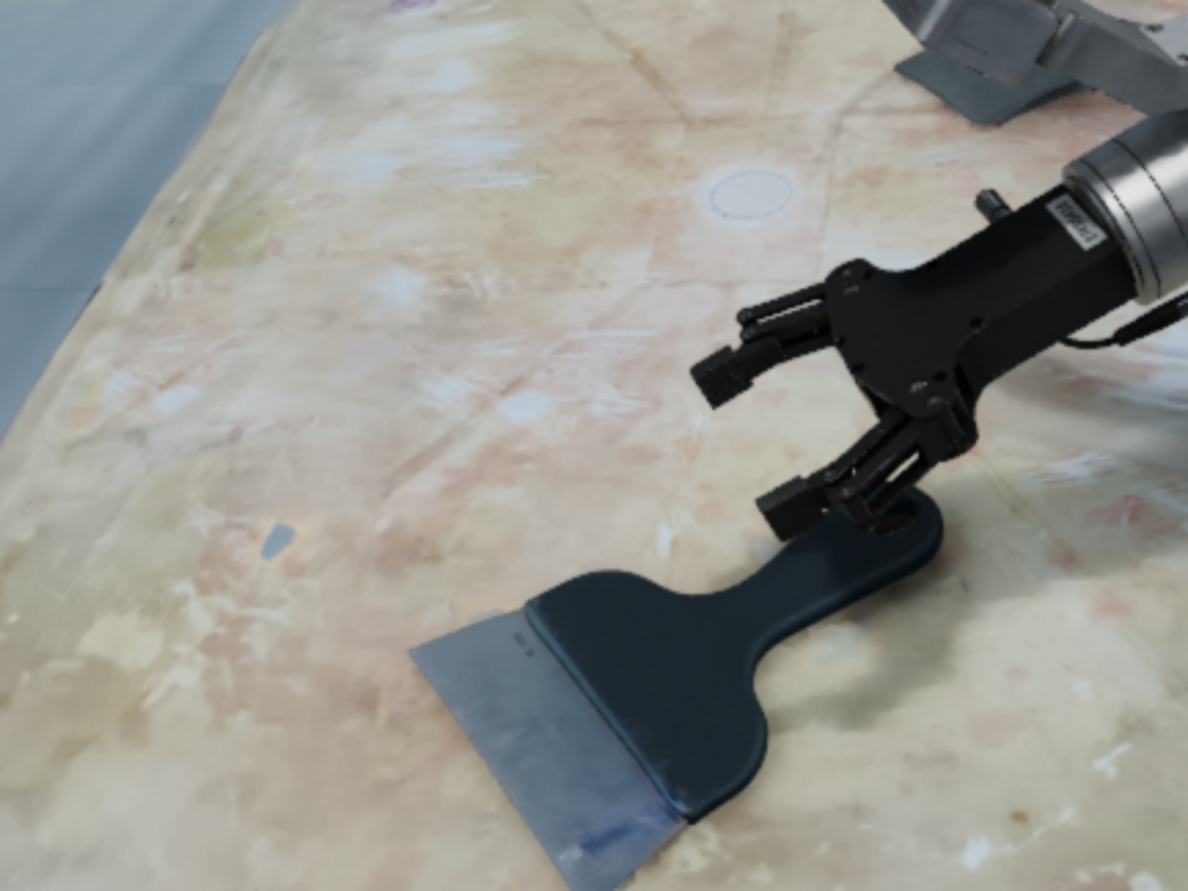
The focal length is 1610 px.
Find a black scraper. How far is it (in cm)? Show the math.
Location: (543, 697)
Edge pixels: (498, 780), (923, 489)
Apparent size = sqrt((923 - 498)**2 + (780 - 489)**2) = 515 px
Physical size ~ 23.3 cm
Depth = focal length * physical size / apparent size = 1610 * 23.3 / 515 = 72.8 cm
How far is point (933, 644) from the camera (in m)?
0.692
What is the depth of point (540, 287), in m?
0.934
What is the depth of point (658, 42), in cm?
113.3
